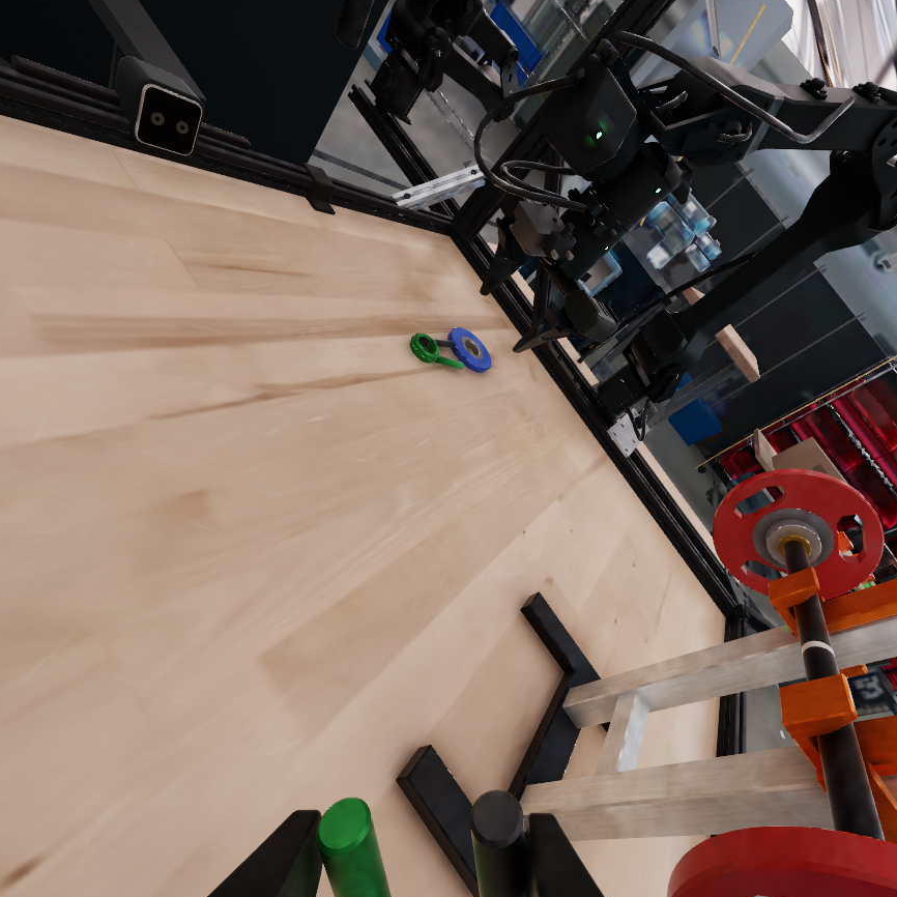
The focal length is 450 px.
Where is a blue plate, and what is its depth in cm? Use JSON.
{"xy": [483, 357], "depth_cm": 54.6}
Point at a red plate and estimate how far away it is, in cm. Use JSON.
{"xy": [735, 539], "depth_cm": 32.1}
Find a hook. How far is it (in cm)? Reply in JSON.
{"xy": [870, 600], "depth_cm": 22.0}
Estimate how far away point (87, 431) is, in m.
0.224
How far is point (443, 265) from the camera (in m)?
0.635
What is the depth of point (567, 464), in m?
0.571
